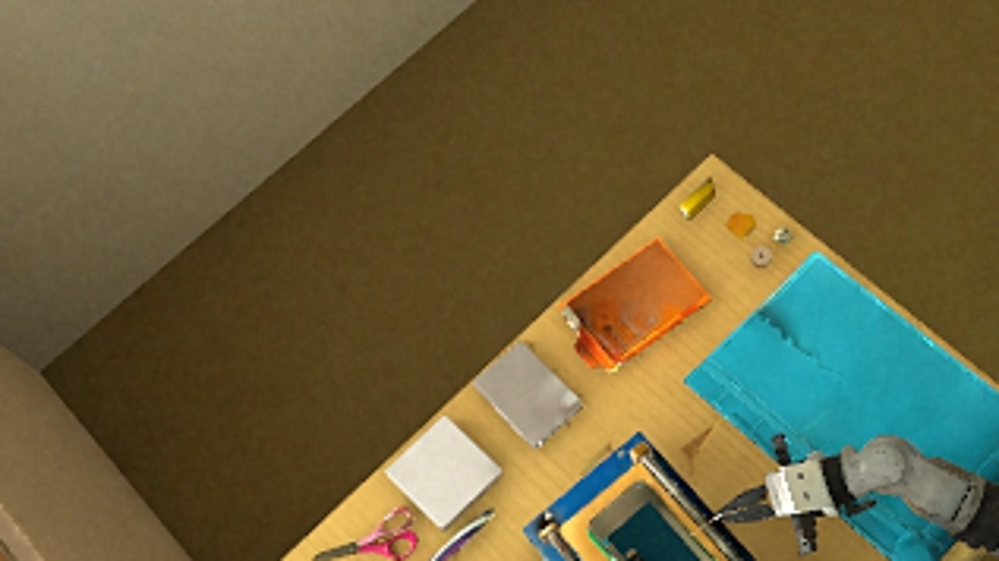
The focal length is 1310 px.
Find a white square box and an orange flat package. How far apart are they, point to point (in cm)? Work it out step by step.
White square box: at (464, 477), depth: about 145.6 cm
Orange flat package: at (650, 310), depth: about 152.4 cm
Offset in the image plane: about 28.0 cm
Depth offset = 152.4 - 145.6 = 6.8 cm
Total distance = sqrt(offset in the image plane^2 + depth offset^2) = sqrt(28.0^2 + 6.8^2) = 28.8 cm
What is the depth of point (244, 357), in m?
2.383
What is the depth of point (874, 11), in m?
2.587
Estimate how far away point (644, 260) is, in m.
1.550
